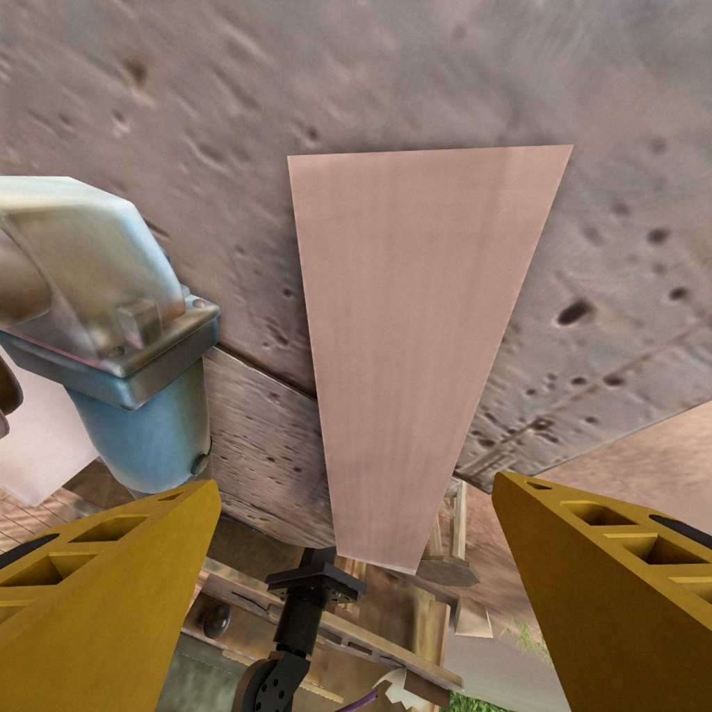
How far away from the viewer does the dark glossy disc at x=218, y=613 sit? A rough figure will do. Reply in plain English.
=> The camera is separated from the dark glossy disc at x=218, y=613 by 105 centimetres.
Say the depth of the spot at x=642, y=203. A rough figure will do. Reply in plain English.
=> Along the camera's viewing axis, the spot at x=642, y=203 is 8 centimetres out.
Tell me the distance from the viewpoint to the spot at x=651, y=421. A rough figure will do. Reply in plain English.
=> The spot at x=651, y=421 lies at roughly 12 centimetres from the camera.
